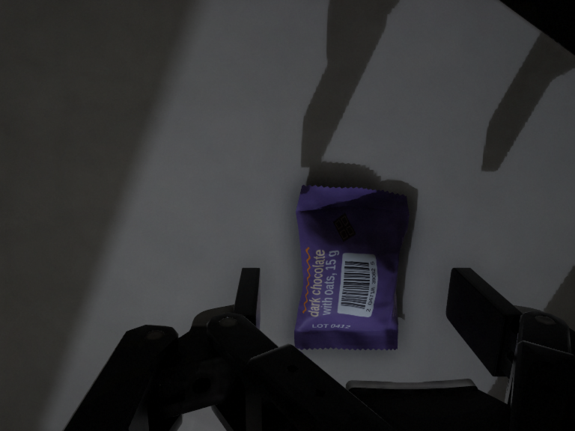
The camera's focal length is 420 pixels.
Robot: what's my move to point 504,200 in my own frame, on all axes? In mm, please. Digits only. Positive means right and down and forward. 73, -27, 24
what move, relative to the hand itself, reaches point 81,10
In mm, please. Digits only. Count right and down and forward as positive. -104, -104, 26
In order to align with point 55,362, should the arm translate left or right? left
How far away along the pointing direction is point 55,362 from the gripper fingertips? In mm, please. Digits only. 24
wrist view, fingers at point 55,362, up or down? down
